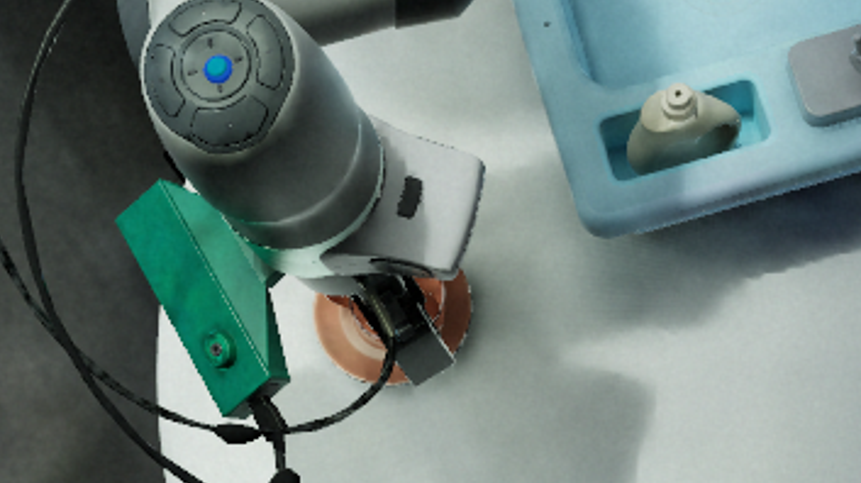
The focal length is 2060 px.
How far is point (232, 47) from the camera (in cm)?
90.8
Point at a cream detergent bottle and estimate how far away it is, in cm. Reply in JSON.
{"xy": [691, 113], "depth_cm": 114.1}
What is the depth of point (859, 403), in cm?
121.6
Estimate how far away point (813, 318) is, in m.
1.24
